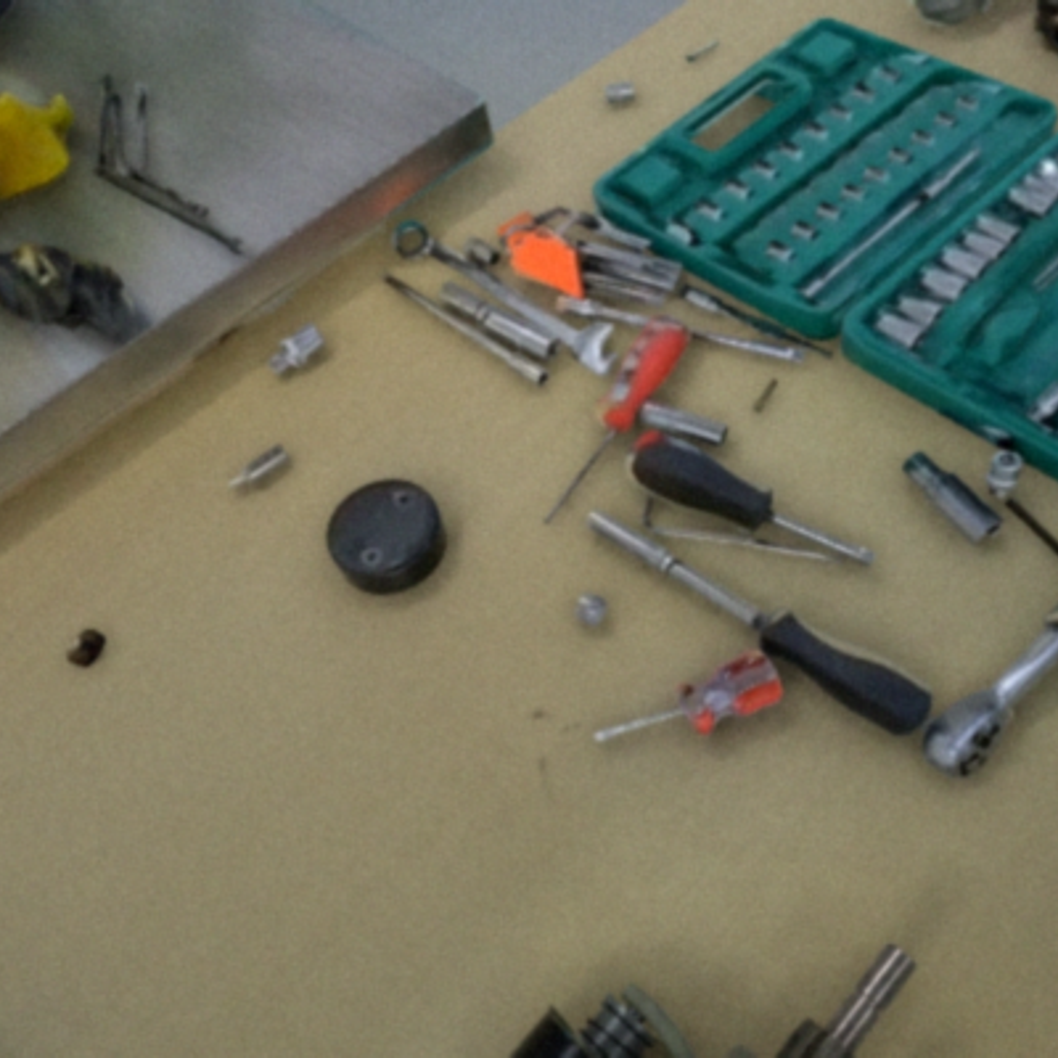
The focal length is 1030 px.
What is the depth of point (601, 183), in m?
0.66
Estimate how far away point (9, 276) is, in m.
0.61
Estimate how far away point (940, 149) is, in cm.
63.1
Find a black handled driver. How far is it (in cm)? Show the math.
Location: (678, 464)
Edges: (629, 448), (864, 566)
Size in the image = sqrt((864 - 629)^2 + (566 - 448)^2) = 263 px
Real size: about 13.0 cm
Distance from the camera = focal length * real size / size in the image = 1030 * 13.0 / 263 = 50.9 cm
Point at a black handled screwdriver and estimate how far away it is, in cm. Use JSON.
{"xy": [863, 681], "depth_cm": 44.3}
